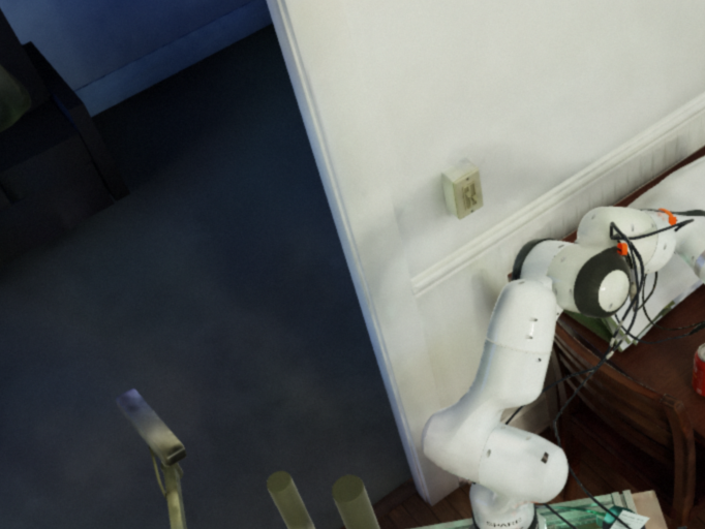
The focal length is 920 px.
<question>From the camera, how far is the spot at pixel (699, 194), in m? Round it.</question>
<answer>about 2.2 meters</answer>
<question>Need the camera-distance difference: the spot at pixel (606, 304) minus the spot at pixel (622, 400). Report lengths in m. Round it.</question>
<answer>about -0.5 meters</answer>
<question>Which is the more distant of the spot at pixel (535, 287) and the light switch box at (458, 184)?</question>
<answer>the light switch box at (458, 184)</answer>
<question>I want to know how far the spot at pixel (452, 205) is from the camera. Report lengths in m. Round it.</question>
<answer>about 2.1 meters</answer>
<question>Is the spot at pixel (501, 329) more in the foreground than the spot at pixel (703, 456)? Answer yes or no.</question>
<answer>yes</answer>
